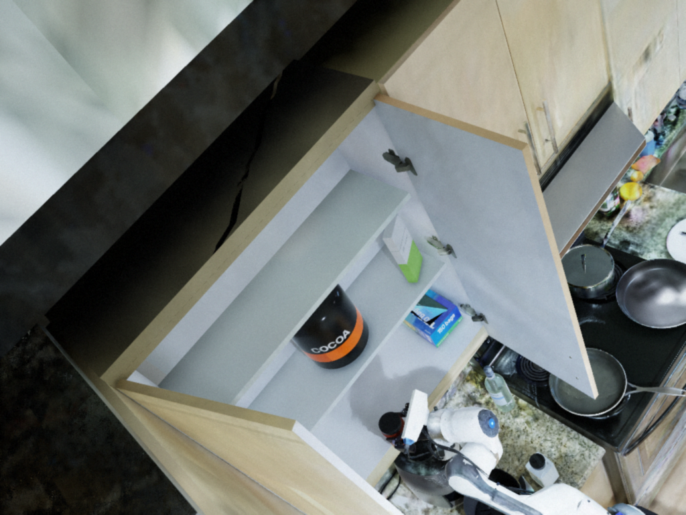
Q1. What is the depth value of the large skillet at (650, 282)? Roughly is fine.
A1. approximately 2.6 m

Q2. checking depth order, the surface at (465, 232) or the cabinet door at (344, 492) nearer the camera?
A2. the cabinet door at (344, 492)

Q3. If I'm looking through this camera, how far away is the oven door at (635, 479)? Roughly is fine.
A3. approximately 2.6 m

